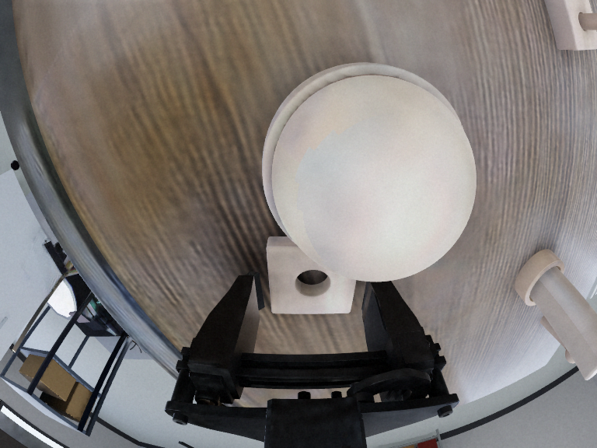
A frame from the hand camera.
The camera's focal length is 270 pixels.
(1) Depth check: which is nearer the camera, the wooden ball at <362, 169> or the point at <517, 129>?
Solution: wooden ball at <362, 169>
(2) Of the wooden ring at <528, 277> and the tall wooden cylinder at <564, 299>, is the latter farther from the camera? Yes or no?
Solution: No.
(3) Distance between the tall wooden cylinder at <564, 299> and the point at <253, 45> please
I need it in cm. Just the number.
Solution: 21.3
